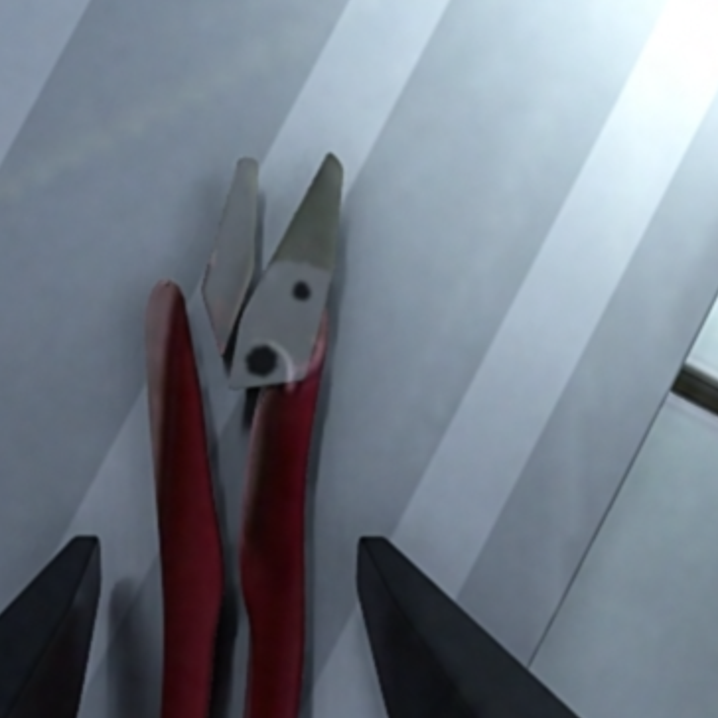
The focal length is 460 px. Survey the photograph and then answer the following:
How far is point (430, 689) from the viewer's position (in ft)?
0.23

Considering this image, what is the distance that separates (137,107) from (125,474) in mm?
70

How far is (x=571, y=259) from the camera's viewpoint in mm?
103

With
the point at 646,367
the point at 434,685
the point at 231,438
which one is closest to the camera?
the point at 434,685

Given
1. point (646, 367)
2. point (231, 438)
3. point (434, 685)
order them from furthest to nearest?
point (646, 367) > point (231, 438) > point (434, 685)

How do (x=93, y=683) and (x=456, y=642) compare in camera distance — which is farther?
(x=93, y=683)

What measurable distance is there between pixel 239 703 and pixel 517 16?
5.52 inches

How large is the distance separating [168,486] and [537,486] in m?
0.07

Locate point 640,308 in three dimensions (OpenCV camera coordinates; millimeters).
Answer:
(48, -14, 110)

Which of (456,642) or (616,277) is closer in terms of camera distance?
(456,642)

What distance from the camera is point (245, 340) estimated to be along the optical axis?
7.9cm

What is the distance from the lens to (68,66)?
63mm

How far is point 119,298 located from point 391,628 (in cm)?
6.4

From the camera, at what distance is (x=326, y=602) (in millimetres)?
104

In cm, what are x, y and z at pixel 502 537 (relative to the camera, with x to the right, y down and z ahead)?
(2.1, 2.9, 11.1)

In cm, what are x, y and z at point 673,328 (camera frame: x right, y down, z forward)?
(5.4, -1.0, 11.3)

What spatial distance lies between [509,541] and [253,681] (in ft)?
0.17

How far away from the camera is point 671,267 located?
4.33 inches

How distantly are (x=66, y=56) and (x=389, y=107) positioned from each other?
0.06 metres

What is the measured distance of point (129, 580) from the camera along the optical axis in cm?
9.0

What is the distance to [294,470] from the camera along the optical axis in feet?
0.29

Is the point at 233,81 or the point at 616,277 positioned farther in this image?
the point at 616,277

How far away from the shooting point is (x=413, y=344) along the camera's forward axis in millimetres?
97
